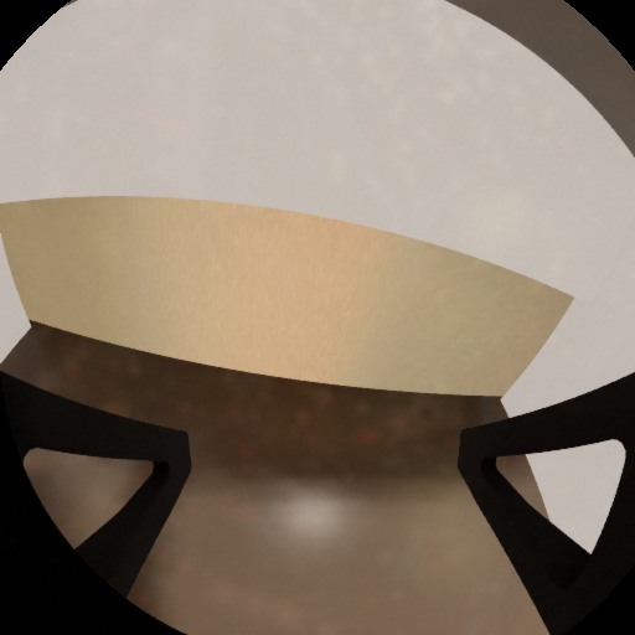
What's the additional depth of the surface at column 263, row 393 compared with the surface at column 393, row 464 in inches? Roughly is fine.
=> 3 inches
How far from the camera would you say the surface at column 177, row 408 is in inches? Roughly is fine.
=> 19 inches
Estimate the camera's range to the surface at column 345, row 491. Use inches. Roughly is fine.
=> 16 inches
